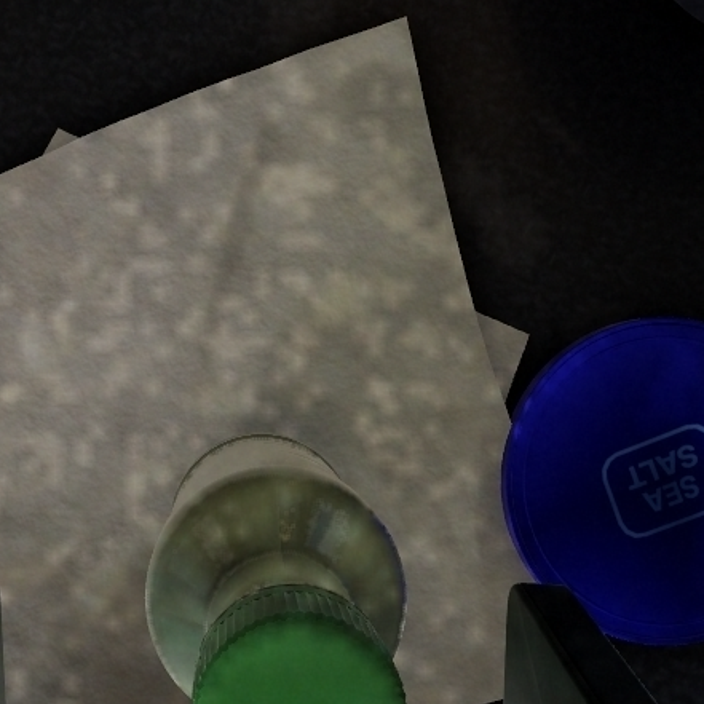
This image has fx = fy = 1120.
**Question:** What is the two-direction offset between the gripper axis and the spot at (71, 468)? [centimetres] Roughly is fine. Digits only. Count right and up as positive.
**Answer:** (-4, -3)

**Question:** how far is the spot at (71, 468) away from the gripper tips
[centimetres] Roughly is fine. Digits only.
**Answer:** 16

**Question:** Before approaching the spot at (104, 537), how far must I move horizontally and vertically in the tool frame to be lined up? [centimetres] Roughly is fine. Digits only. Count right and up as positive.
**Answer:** (-4, -4)

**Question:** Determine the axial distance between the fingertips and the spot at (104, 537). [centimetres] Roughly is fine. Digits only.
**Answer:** 15

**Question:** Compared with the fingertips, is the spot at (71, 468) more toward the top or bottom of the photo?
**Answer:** top

